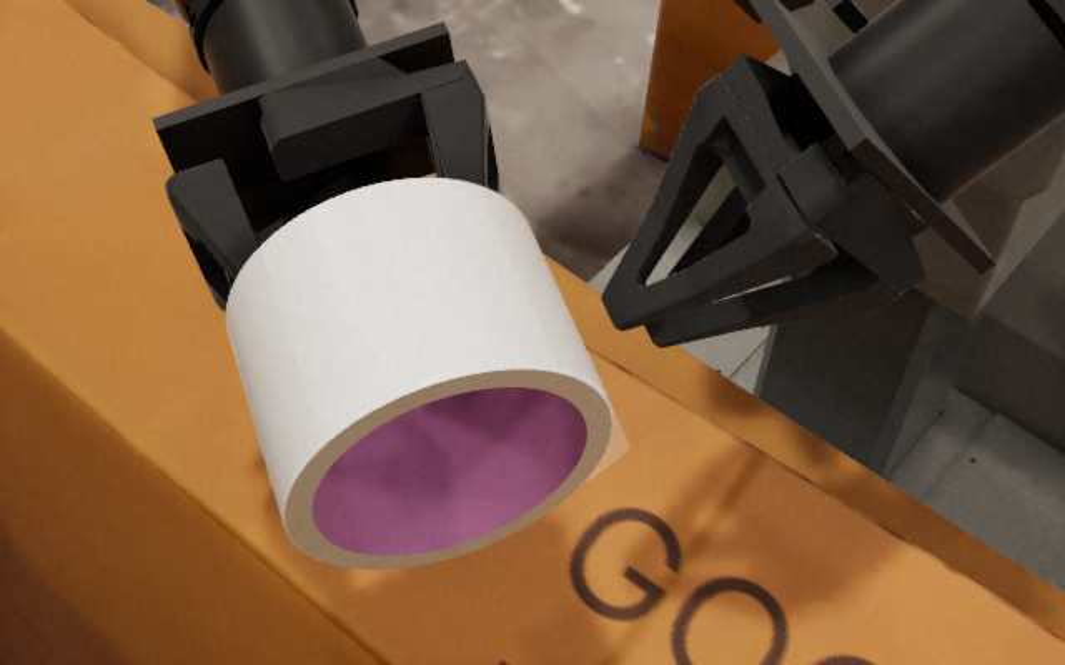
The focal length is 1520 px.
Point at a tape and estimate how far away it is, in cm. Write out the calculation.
Position in the image: (375, 265)
Edges: (248, 401), (567, 308)
Size in pixels = √((567 - 248)² + (401 - 308)²) = 332 px
True size ≈ 9.8 cm
Distance from the camera = focal length × true size / size in pixels = 1520 × 9.8 / 332 = 44.9 cm
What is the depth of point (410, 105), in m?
0.50
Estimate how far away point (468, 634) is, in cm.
59.4
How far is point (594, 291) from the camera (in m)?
0.72
